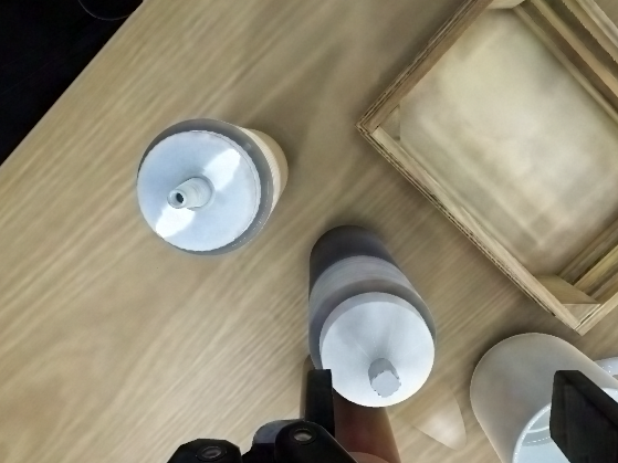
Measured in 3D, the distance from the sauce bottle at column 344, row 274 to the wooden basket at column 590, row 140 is 197 millimeters.
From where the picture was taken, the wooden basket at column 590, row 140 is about 325 millimeters away.
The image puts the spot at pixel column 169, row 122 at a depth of 329 millimeters.
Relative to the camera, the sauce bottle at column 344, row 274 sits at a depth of 217 millimeters.
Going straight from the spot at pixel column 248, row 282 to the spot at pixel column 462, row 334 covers 141 millimeters.
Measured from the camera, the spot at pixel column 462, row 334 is 348 millimeters away.
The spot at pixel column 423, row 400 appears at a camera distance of 356 millimeters.
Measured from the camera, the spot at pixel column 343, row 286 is 202 millimeters away.
